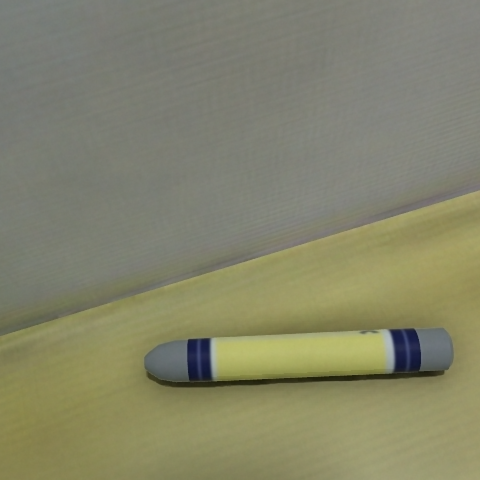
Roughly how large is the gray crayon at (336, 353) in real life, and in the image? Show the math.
Actual size ~ 7.2 cm
Edges: (144, 362), (452, 348)
Size in pixels = sqrt((452 - 144)**2 + (362 - 348)**2) = 308 px
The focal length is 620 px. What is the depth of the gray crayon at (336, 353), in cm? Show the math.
Depth = focal length * actual size / size in pixels = 620 * 7.2 / 308 = 14.5 cm
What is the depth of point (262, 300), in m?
0.165
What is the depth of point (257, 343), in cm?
14.8
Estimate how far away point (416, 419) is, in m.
0.145
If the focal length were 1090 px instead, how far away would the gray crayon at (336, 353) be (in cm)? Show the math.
Depth = focal length * actual size / size in pixels = 1090 * 7.2 / 308 = 25.5 cm
